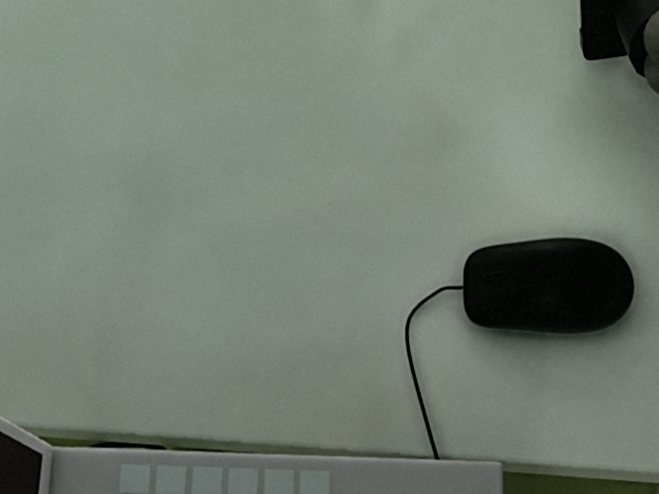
Not the pixel distance, the real one: how far is the spot at column 60, row 230 from the black computer mouse at column 531, row 278 in inches?
Answer: 12.9
depth from camera for the black computer mouse at column 531, row 278
Report lengths in inches.
Answer: 37.9
Depth reading at the spot at column 171, row 253 in inches?
Answer: 40.7
What's the camera's distance to the spot at column 191, row 333 in inches?
Answer: 39.8
Report the point-to-point distance between the spot at column 191, row 333 and the spot at column 546, row 146. Report lengths in inches.
Answer: 10.8
